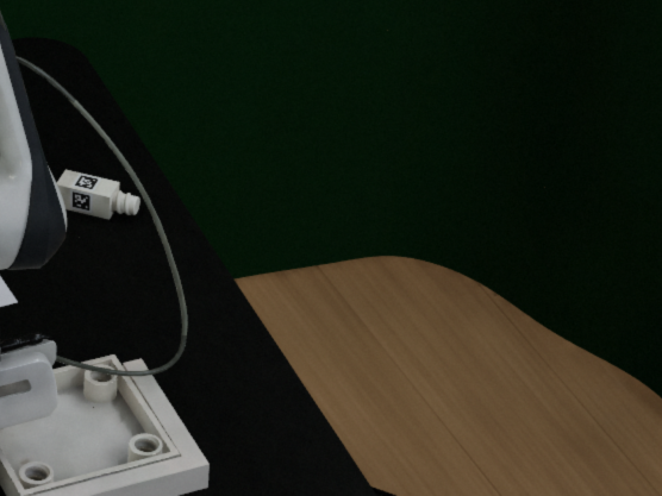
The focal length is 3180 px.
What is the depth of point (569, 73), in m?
4.191
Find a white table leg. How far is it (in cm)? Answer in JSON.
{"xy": [99, 192], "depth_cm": 336.3}
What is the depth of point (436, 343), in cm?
440.1
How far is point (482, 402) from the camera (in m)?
4.300
